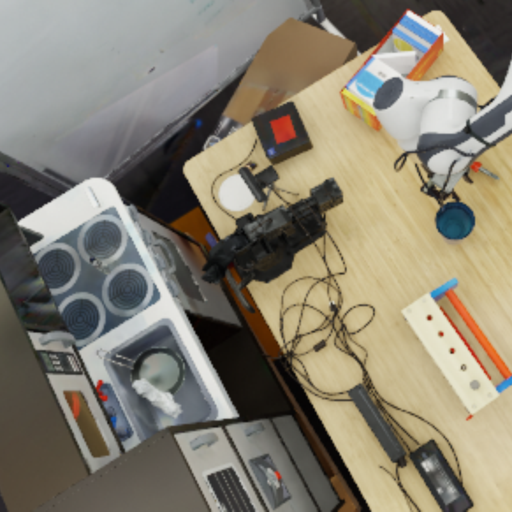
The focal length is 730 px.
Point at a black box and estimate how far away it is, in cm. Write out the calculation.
Pixel: (273, 131)
Edge pixels: (271, 109), (291, 156)
Span in pixels = sqrt((291 - 271)^2 + (156 - 109)^2) = 51 px
True span: about 12.4 cm
Depth = focal length * true span / span in pixels = 730 * 12.4 / 51 = 177.5 cm
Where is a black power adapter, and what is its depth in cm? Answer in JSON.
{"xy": [428, 463], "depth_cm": 152.3}
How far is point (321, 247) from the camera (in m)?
1.695
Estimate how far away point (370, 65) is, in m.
1.688
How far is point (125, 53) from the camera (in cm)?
201.6
